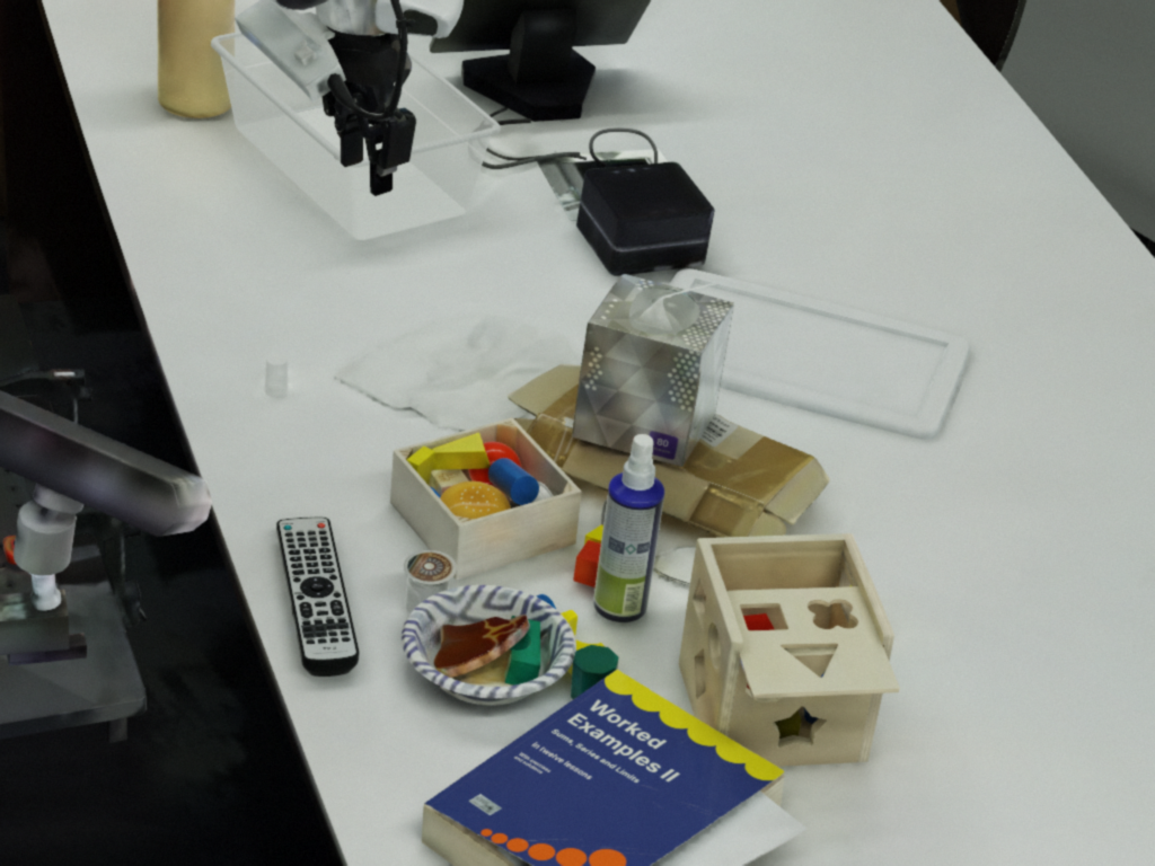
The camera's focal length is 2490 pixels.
Say which is nearer to the lens: the white plastic lid at pixel <764, 347> or the spray bottle at pixel <626, 589>. -> spray bottle
Tell me how wide the spray bottle at pixel <626, 589> is. Give it in cm. -> 5
If I'm looking through this camera, how far away is the tissue box at pixel <677, 365>, in cm? -> 232
